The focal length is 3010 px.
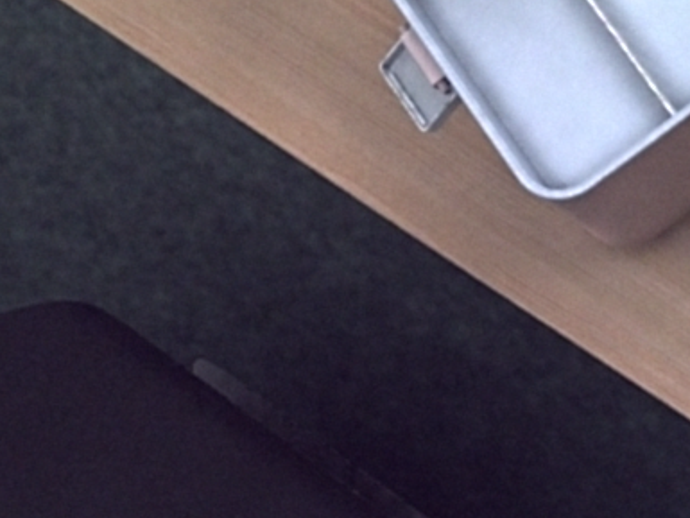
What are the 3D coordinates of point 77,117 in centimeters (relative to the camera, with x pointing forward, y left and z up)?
(238.8, 21.2, 11.2)

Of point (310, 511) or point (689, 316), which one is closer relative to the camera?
point (689, 316)

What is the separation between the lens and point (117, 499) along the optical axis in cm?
196.0

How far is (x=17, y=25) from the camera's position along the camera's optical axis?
2426mm

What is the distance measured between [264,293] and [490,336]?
186 mm

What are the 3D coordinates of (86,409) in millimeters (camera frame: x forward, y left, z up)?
(1981, 170, -99)

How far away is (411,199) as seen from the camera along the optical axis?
1596mm

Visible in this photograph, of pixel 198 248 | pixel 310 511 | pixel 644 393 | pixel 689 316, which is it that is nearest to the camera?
pixel 689 316

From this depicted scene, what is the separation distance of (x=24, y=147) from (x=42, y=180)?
33 mm

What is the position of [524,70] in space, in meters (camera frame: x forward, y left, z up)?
(1.478, -0.088, 0.092)

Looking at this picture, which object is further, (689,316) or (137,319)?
(137,319)

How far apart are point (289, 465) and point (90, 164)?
0.524 m

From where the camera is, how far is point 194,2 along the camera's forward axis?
1.666m

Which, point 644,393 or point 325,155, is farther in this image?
point 644,393

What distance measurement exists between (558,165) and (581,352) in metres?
0.754

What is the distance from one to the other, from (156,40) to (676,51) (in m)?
0.342

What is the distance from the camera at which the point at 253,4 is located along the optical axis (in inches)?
65.08

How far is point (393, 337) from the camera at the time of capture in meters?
2.256

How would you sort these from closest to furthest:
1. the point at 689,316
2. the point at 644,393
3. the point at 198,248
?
the point at 689,316 < the point at 644,393 < the point at 198,248

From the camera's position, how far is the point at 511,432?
2.208m

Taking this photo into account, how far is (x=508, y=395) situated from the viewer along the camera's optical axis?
2216 millimetres

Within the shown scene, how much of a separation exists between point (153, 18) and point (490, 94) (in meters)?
0.266

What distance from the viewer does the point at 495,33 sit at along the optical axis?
148.8 centimetres
